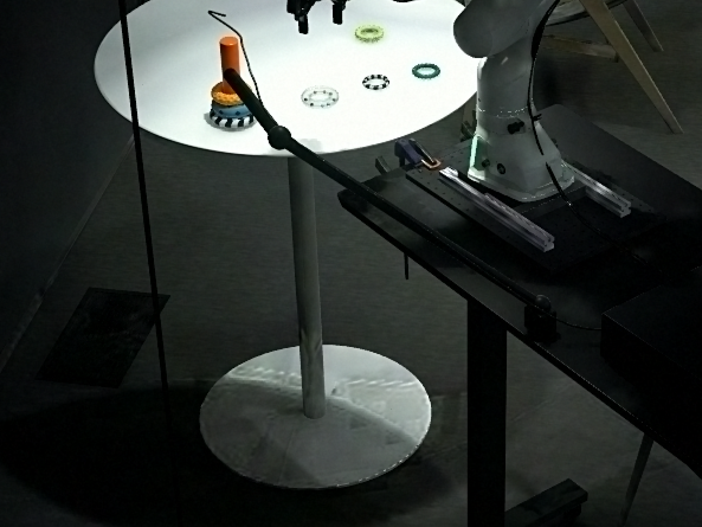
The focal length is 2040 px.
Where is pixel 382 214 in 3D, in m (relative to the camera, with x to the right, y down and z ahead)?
(0.064, -0.097, 4.092)

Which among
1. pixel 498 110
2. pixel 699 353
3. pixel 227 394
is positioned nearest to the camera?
pixel 699 353

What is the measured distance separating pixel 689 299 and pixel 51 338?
2441 mm

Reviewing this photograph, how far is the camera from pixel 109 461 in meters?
5.17

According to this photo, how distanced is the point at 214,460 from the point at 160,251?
0.99m

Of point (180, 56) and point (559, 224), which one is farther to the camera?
point (180, 56)

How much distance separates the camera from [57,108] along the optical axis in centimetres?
581.5

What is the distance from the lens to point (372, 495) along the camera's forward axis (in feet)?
16.50

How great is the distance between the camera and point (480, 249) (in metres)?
3.98

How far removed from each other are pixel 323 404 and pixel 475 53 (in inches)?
63.26

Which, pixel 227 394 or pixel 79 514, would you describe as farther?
pixel 227 394

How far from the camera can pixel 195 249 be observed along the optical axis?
597.5cm

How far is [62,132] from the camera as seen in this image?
19.261 feet

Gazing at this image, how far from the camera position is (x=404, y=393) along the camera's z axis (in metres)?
5.34

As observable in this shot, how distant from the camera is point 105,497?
5057 mm

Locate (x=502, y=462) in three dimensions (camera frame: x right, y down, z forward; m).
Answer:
(0.345, 0.452, 4.641)

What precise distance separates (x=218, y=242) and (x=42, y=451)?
1.04 metres
